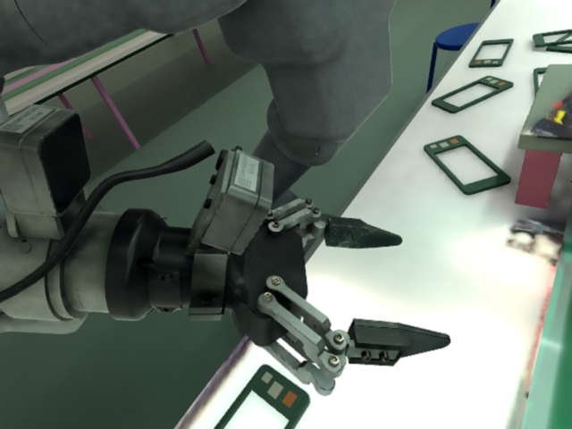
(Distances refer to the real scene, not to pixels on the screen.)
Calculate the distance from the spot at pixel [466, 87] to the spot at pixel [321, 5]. 0.562 m.
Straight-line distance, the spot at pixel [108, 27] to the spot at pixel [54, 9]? 0.050 m.
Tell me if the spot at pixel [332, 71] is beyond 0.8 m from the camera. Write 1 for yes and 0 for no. 0
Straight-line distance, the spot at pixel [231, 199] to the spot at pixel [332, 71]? 0.411 m.
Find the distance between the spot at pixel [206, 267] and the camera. 0.191 m.
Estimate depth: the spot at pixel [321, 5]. 0.411 m.
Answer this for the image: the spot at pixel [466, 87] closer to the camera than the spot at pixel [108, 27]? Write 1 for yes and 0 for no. 0
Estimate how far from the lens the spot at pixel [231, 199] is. 0.158 m.
